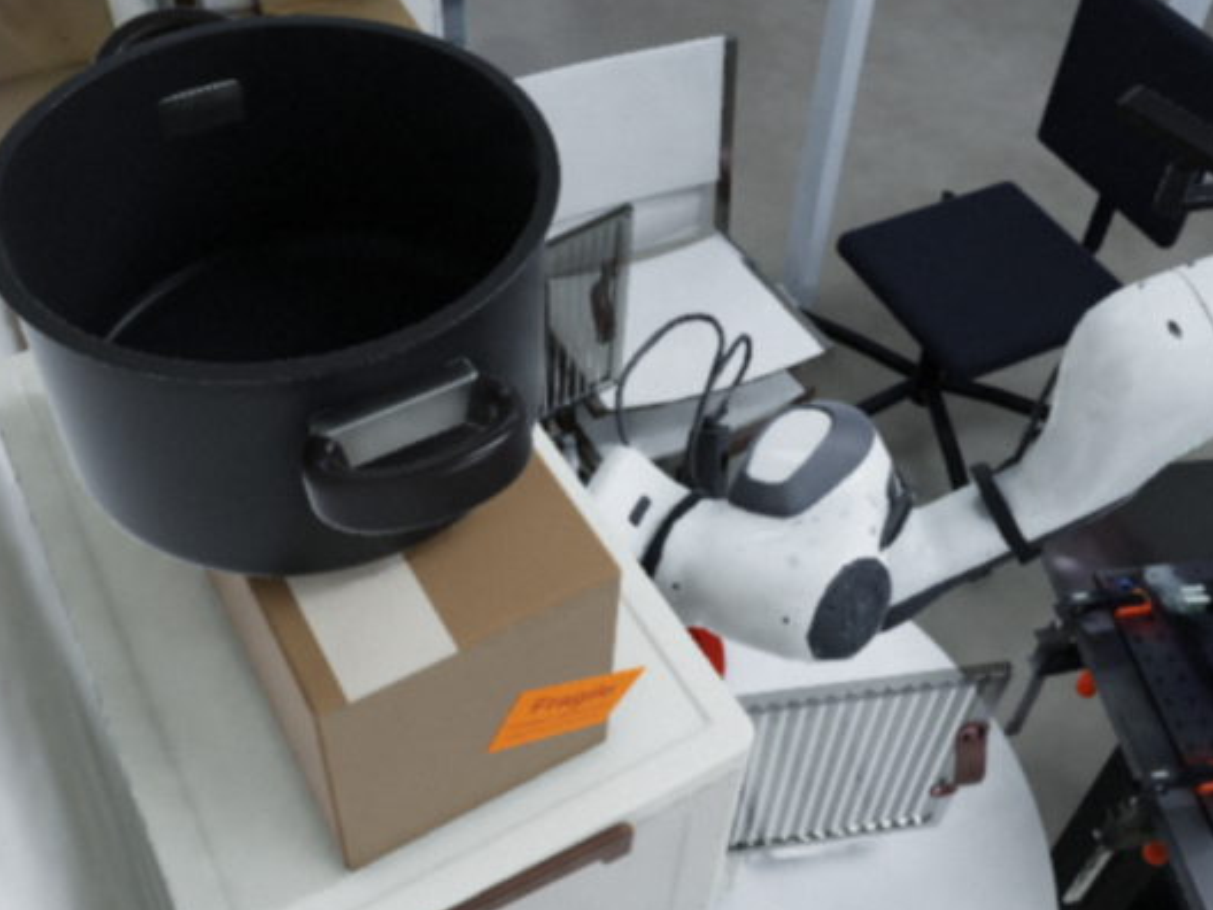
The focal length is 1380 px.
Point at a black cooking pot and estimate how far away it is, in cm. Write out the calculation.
Location: (155, 249)
Endpoints: (241, 573), (278, 16)
Apparent size = sqrt((278 - 241)^2 + (573 - 16)^2) = 558 px
Physical size ≈ 26.7 cm
Distance from the camera = focal length * physical size / apparent size = 1380 * 26.7 / 558 = 66.0 cm
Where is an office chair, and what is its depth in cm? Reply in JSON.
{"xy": [961, 260], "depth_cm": 265.7}
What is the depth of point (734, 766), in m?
0.73
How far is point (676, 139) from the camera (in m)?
2.34
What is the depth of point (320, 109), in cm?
69.4
